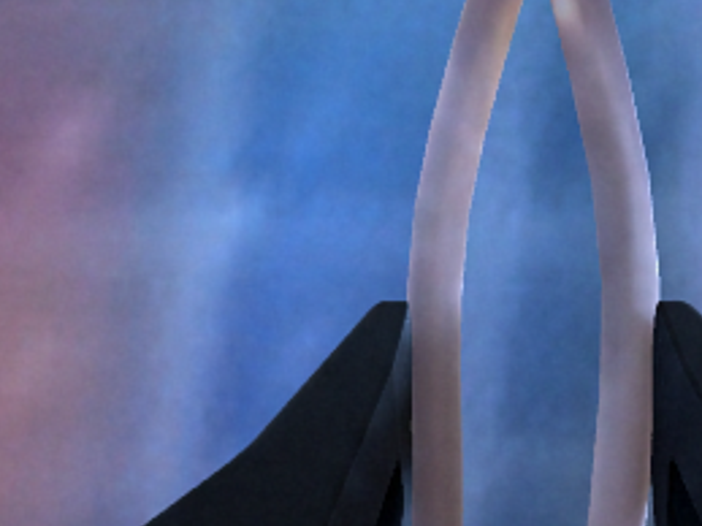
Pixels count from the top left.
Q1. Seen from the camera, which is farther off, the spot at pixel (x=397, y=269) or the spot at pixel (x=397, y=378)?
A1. spot at pixel (x=397, y=269)

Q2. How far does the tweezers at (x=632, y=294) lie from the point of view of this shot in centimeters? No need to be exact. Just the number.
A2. 11

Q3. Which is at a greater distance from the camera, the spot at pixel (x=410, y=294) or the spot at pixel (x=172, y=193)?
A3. spot at pixel (x=172, y=193)

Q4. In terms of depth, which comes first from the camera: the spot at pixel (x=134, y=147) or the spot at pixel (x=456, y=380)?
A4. spot at pixel (x=456, y=380)

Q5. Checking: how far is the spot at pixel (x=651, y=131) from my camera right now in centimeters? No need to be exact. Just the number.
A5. 16

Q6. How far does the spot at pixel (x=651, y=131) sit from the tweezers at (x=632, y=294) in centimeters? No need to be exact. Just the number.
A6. 5

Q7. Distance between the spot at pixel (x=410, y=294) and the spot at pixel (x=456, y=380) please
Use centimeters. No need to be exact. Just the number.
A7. 1

